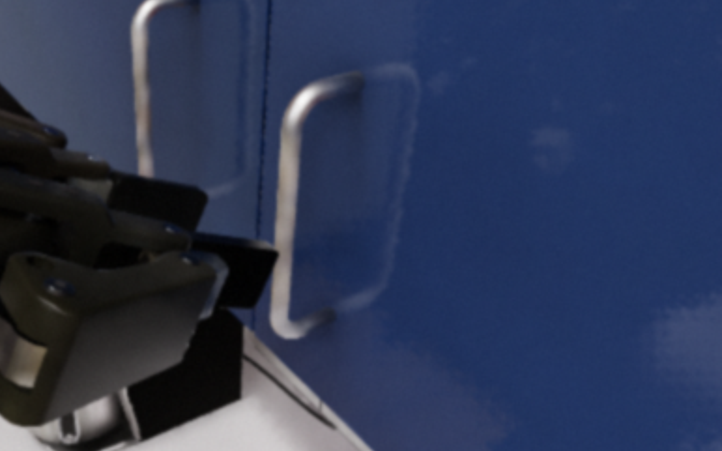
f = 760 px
Q: Is it the case that point (72, 240) lies farther from the camera than point (85, 87)?
A: No.
Q: Is it the case that point (148, 354) lies farther from the camera than point (217, 154)?
A: No.
Q: Is it the case that point (558, 58) lies farther from the camera than point (519, 315)?
A: No.
Q: How far apart, point to point, are point (558, 58) and point (519, 315)?
A: Approximately 79 mm.
